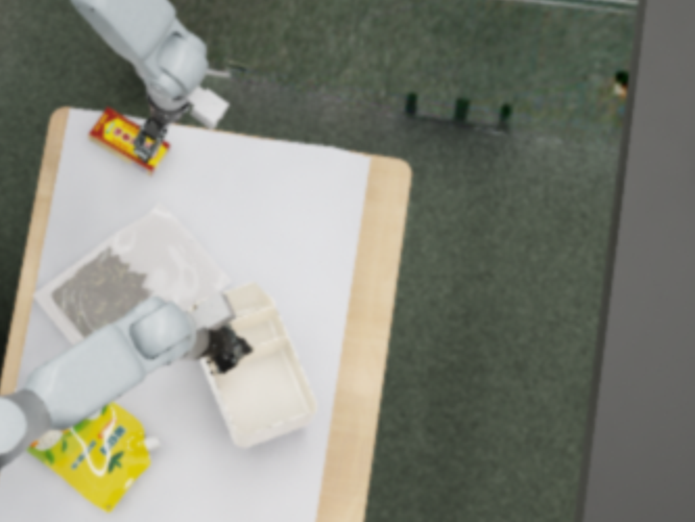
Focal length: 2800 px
The depth gap between the spot at pixel (272, 408) and the farther spot at pixel (577, 368) is 0.77 m.
Taking depth into account, the spot at pixel (88, 387) and the spot at pixel (541, 268) are 1.45 m apart.
The distance of the spot at pixel (412, 366) from the spot at pixel (581, 264) is about 0.38 m.
The direct distance between the spot at pixel (464, 370) and the spot at pixel (577, 368) works out to 0.21 m.
The depth of the spot at pixel (581, 264) is 5.18 m.
The camera depth at the spot at pixel (541, 268) is 5.17 m.
